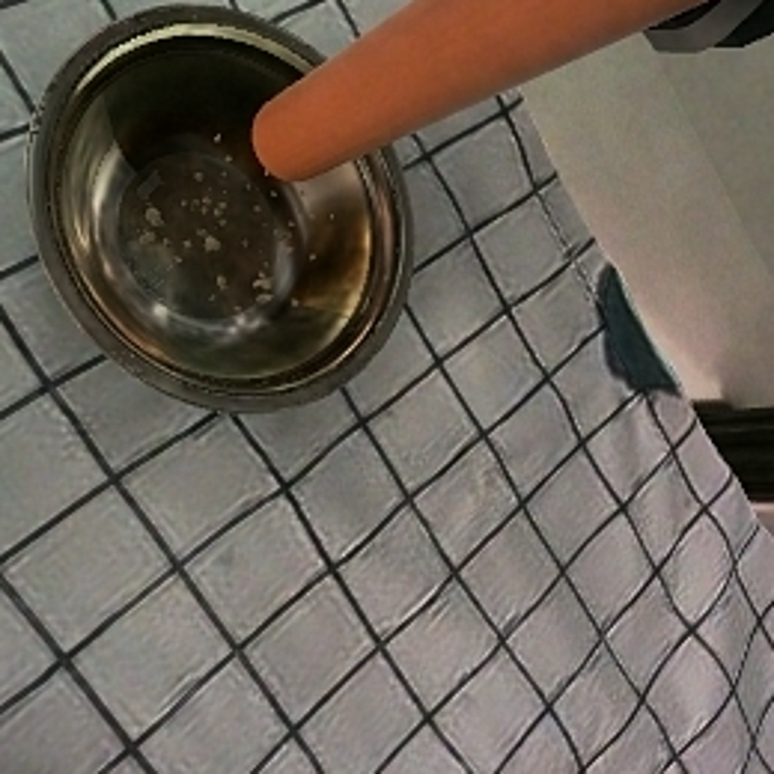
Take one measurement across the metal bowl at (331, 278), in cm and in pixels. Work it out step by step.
Physical size ≈ 13.2 cm
Opposite edges: (86, 39), (347, 383)
Apparent size = sqrt((347 - 86)^2 + (383 - 39)^2) = 432 px
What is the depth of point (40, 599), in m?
0.286
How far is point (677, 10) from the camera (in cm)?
14.1
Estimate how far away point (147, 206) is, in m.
0.311
